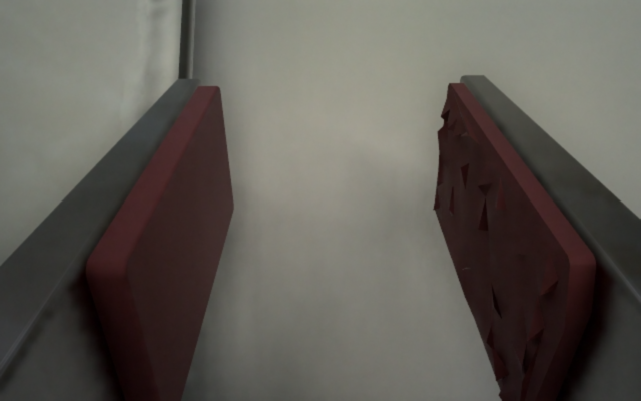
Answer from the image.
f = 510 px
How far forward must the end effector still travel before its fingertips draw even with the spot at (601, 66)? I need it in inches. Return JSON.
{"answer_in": 1.3}
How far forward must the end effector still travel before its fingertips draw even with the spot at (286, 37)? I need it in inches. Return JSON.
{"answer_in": 1.5}
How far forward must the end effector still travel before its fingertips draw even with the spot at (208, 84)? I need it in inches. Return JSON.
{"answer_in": 1.2}
